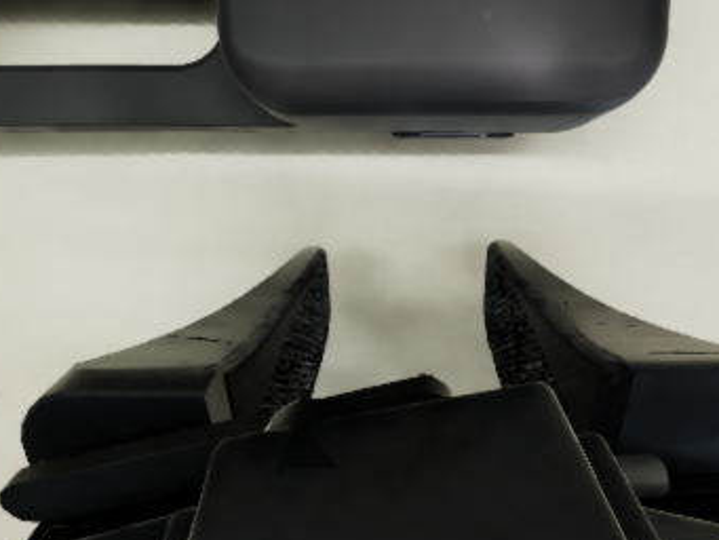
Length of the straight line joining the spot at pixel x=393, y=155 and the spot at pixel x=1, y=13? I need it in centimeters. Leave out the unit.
12.4
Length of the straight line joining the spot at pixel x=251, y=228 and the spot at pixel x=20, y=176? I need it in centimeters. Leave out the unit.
7.4
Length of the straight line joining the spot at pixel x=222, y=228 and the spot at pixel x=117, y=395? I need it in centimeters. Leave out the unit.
9.5
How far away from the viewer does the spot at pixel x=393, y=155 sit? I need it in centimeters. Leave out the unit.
13.5
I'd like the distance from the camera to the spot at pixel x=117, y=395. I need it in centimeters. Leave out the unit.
5.8
